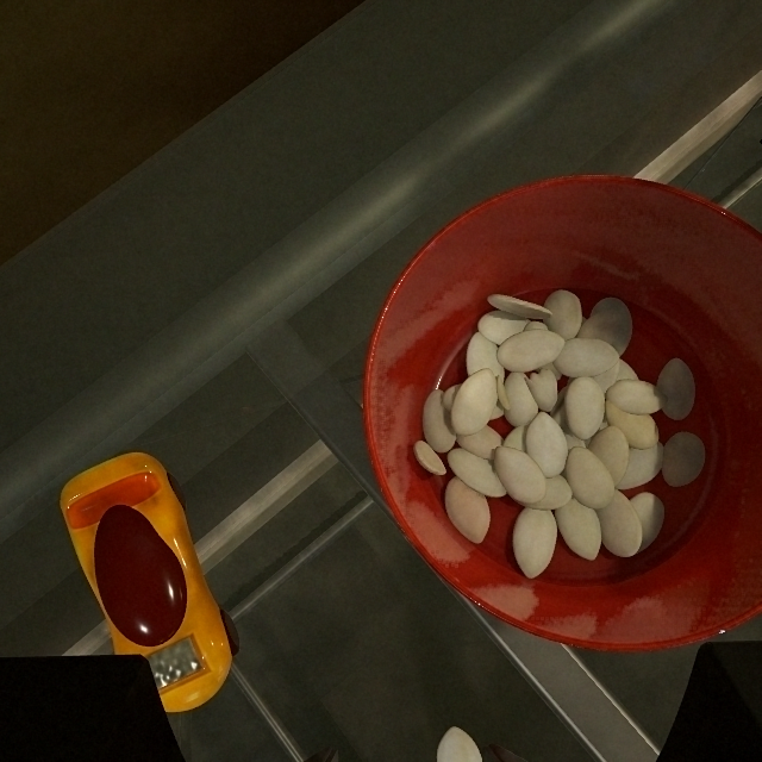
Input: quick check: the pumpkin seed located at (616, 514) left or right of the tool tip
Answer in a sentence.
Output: To bring the tool in line with the pumpkin seed located at (616, 514), nudge it right.
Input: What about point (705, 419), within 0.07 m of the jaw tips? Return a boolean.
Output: False
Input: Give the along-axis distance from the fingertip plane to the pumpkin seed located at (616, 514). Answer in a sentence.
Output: Looking down the gripper's axis, the fingertips are behind the pumpkin seed located at (616, 514) by 0.080 m.
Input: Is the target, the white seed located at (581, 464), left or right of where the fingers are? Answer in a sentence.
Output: Aligning the TCP with the white seed located at (581, 464) requires a shift to the right.
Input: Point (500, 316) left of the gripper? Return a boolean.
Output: False
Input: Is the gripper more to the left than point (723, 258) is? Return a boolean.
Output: True
